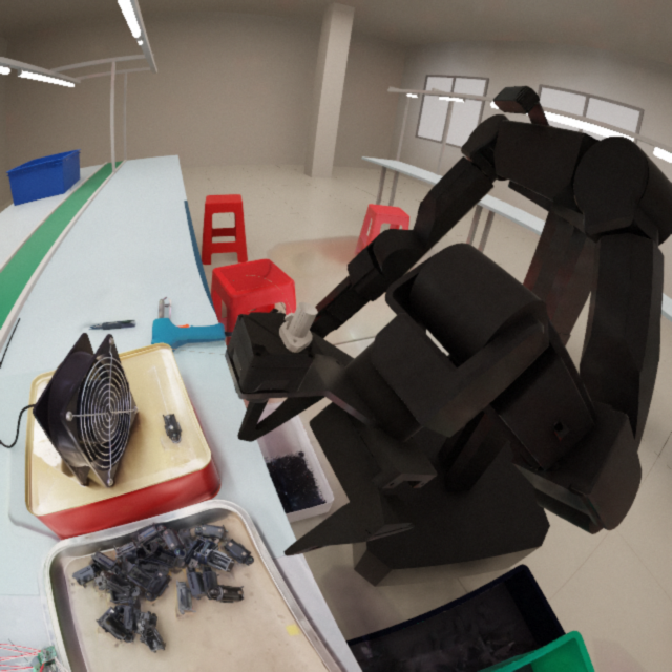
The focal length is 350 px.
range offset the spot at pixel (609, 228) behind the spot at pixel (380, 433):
12.8 cm
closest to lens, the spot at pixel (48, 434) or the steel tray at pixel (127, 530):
the spot at pixel (48, 434)
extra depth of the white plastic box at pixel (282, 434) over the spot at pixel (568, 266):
82.5 cm
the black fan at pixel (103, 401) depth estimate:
29.3 cm
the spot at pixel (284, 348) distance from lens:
12.1 cm
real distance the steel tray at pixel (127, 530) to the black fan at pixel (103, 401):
14.6 cm
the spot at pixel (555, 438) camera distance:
23.4 cm
